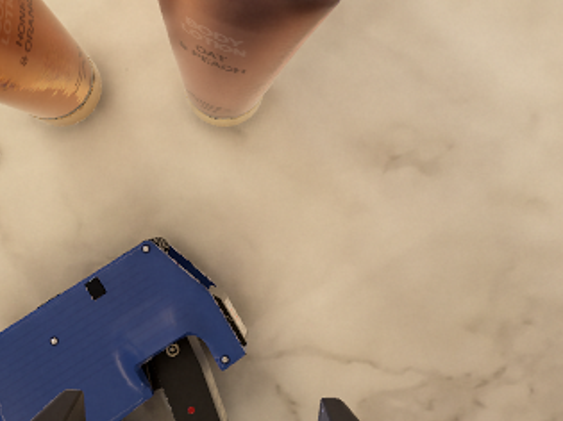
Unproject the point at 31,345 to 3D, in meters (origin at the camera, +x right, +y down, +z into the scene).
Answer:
(-0.128, 0.069, 0.343)

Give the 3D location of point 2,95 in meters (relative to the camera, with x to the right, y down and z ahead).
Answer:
(-0.118, -0.048, 0.276)

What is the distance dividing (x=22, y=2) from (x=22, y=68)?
1.07 inches

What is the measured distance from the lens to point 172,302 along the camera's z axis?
1.128ft

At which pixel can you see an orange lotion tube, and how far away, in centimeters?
(13, 56), 26.3 centimeters

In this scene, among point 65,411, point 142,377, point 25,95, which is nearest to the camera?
point 65,411

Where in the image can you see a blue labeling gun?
(149,316)

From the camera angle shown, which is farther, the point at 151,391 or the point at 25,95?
the point at 151,391

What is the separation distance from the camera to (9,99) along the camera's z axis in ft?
0.938

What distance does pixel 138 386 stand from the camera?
343mm

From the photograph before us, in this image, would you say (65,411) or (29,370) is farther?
(29,370)

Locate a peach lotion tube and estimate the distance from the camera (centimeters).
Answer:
(213, 8), 23.4 centimeters

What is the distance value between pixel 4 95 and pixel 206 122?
142mm

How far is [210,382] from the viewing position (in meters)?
0.361

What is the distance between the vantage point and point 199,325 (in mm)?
344

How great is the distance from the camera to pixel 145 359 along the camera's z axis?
33.9 cm

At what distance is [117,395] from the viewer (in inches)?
13.54

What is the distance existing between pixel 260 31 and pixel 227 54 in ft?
0.094

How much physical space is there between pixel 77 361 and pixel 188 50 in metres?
0.170

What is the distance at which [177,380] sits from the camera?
35.3 cm
